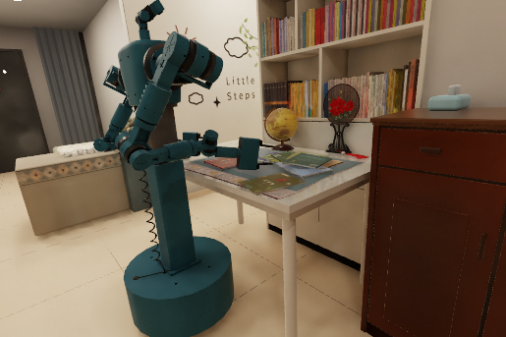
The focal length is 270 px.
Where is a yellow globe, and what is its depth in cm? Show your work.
Location: (276, 124)
Opposite edges: (276, 150), (283, 108)
Apparent size = √((283 - 276)² + (150 - 108)²) = 43 px
Real size ≈ 27.4 cm
Distance = focal length × real size / apparent size = 270 × 27.4 / 43 = 172.0 cm
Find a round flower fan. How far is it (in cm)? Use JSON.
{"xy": [344, 111], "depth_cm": 150.3}
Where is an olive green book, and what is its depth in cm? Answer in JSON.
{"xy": [252, 184], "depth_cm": 111.1}
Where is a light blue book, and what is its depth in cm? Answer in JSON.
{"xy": [301, 174], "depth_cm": 117.6}
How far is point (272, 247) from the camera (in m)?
2.042
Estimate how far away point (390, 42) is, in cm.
152.5
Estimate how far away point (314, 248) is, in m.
1.952
